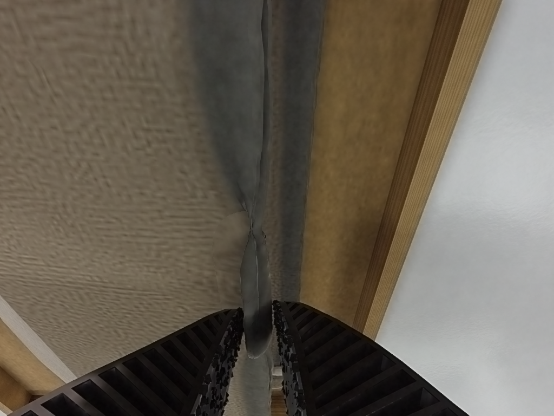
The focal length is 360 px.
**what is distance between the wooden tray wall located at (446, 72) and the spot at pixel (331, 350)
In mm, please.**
Approx. 81 millimeters.

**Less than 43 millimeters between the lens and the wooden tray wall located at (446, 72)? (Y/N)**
N.

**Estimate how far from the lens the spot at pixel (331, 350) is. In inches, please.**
Approx. 2.7 inches.

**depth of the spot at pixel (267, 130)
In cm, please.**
Approx. 6.4 centimeters.

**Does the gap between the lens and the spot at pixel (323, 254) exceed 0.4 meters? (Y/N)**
N.

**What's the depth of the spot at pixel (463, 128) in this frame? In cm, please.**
Approx. 14.1 centimeters.

